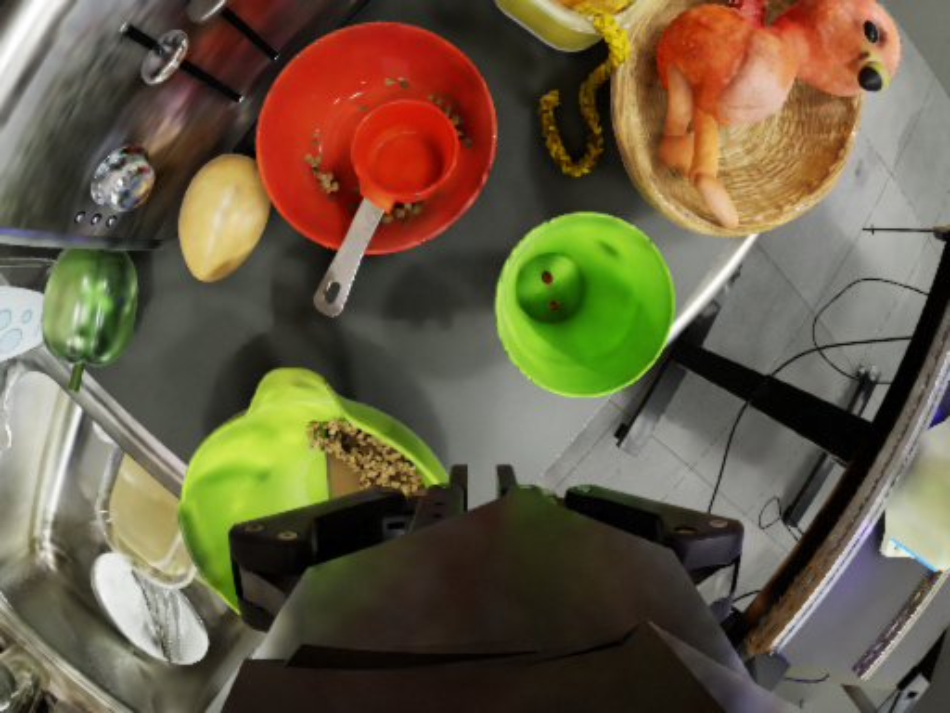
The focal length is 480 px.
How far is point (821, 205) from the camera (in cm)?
112.2
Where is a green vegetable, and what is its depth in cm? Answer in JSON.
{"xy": [78, 316], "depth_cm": 24.9}
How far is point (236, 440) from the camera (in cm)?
29.4
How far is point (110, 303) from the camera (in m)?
0.263
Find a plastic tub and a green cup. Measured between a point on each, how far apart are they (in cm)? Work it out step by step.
Plastic tub: at (557, 32), depth ≈ 25.0 cm
Green cup: at (628, 333), depth ≈ 25.3 cm
Offset across the image ≈ 19.1 cm
Depth offset = 25.3 − 25.0 = 0.3 cm
Straight-line distance = √(offset across the image² + depth offset²) = √(19.1² + 0.3²) = 19.1 cm
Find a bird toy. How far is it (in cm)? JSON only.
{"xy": [843, 36], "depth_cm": 17.6}
